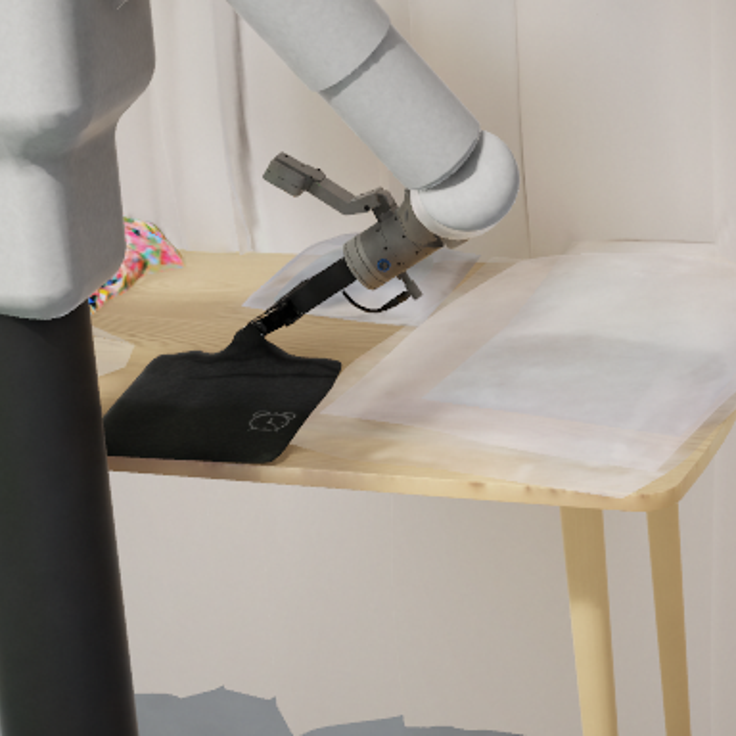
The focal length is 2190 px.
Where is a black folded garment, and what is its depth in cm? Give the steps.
Pixel: (227, 401)
Endpoints: (126, 390), (321, 399)
Apparent size = √((321 − 126)² + (399 − 390)²) = 195 px
True size ≈ 20.7 cm
Depth = focal length × true size / apparent size = 2190 × 20.7 / 195 = 232.5 cm
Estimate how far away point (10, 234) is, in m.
1.81
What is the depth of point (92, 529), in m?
1.96
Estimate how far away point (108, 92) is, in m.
1.78
